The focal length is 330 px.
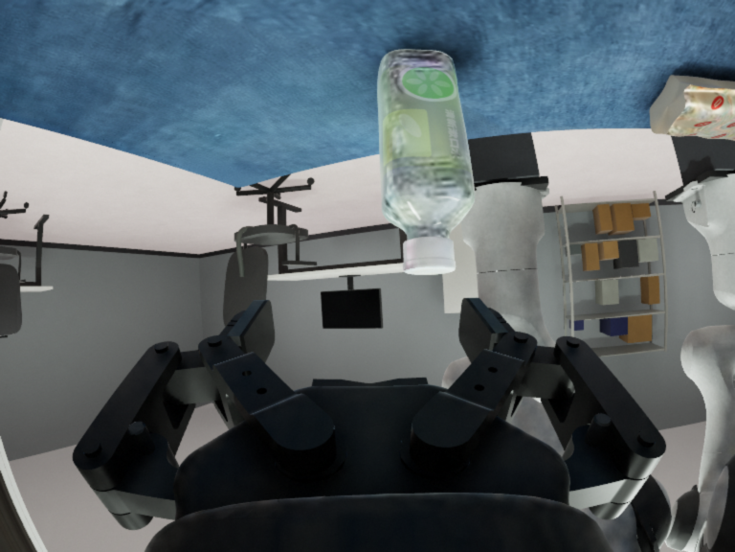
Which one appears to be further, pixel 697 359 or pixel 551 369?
pixel 697 359

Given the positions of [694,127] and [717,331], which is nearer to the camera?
[694,127]

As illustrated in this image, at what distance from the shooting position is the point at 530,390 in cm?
9.9

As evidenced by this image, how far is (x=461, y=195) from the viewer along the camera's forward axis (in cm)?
17.7

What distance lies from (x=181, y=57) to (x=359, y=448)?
0.246 meters

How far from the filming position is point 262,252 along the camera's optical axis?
202.3 cm

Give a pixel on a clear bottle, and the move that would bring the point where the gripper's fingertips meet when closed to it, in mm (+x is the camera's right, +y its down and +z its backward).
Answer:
(422, 206), offset (31, -56, -27)

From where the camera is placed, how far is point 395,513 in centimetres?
2.3

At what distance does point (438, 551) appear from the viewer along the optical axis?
19 millimetres

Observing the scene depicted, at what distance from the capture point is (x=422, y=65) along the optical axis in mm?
189

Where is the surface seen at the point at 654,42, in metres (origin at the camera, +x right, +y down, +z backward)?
(0.208, -0.169, -0.133)

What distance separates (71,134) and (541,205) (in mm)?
657

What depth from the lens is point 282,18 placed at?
6.01 inches

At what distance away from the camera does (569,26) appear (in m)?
0.146

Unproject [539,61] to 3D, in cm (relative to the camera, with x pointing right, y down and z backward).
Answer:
(13.0, -16.2, -19.2)

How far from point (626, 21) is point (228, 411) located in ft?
0.971

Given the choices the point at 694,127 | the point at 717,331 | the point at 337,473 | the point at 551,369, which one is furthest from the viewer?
the point at 717,331

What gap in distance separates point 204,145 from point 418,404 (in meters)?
0.343
